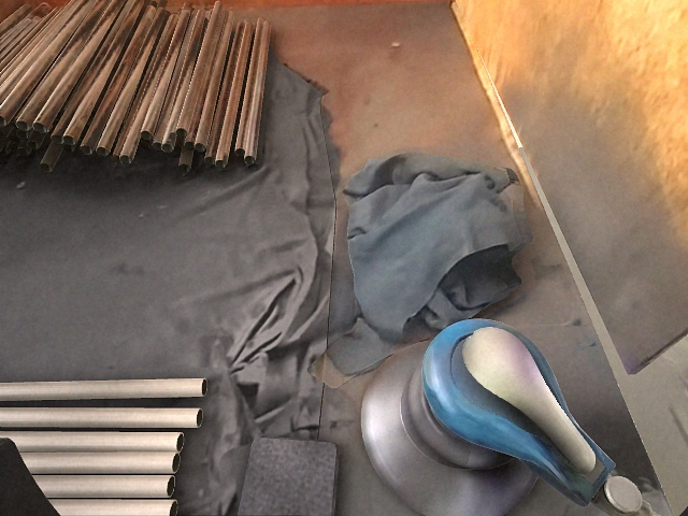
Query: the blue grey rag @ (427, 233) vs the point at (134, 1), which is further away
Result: the point at (134, 1)
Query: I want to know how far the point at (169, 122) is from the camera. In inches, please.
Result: 19.0 inches
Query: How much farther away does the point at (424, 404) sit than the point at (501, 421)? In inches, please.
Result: 2.0 inches
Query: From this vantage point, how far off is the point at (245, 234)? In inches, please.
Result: 16.5 inches
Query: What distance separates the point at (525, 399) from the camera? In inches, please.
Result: 8.5 inches
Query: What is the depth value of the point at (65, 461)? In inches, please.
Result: 11.0 inches
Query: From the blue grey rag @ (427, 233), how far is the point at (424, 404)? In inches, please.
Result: 5.6 inches
